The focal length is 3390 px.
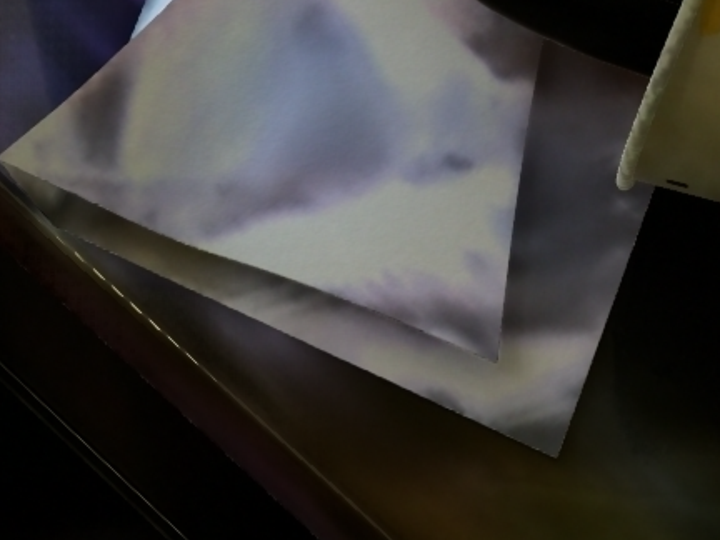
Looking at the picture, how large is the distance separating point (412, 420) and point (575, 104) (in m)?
0.070

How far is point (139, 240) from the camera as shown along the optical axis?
0.596m

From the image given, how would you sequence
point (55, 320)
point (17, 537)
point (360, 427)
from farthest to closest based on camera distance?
1. point (17, 537)
2. point (55, 320)
3. point (360, 427)

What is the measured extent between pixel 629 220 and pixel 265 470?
78 mm

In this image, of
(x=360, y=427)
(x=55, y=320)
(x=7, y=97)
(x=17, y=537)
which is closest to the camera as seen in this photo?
(x=360, y=427)

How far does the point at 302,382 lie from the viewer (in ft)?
1.905

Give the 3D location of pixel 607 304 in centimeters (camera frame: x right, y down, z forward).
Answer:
(4.3, 0.6, 58.5)

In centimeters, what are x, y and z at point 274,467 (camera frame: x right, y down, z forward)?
(-1.5, 3.4, 57.6)

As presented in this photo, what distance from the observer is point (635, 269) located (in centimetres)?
59.0

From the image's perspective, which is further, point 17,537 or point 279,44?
point 17,537

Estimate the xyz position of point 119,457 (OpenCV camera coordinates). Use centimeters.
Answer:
(-5.0, 3.9, 70.9)

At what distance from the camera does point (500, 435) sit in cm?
57.3

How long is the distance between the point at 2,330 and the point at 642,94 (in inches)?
7.08

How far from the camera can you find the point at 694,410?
0.574 m

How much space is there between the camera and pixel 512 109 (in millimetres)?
603

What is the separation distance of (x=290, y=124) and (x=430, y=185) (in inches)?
1.10

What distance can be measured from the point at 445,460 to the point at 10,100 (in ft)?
0.356

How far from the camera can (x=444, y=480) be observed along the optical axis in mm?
569

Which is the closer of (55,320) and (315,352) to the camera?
(315,352)

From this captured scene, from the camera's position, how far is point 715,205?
59.6 centimetres

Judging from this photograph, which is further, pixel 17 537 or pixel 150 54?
pixel 17 537

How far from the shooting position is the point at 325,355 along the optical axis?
0.583m
